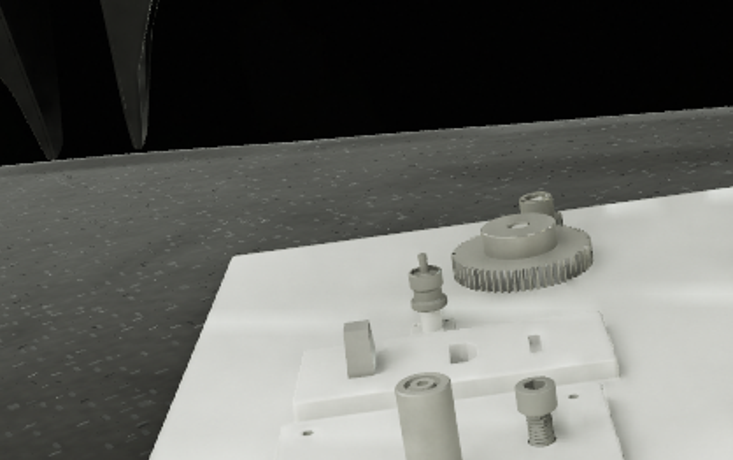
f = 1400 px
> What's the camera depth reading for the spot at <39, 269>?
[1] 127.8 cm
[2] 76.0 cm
[2] 76.0 cm
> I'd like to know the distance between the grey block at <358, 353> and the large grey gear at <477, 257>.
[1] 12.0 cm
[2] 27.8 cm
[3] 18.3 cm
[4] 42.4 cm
[1] 12.0 cm
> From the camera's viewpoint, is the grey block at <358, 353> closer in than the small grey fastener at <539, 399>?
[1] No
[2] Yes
[1] No
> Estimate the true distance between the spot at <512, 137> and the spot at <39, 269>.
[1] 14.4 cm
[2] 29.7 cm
[2] 29.7 cm
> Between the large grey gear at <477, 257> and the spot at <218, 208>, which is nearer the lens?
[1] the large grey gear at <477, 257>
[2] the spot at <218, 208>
[1] the large grey gear at <477, 257>
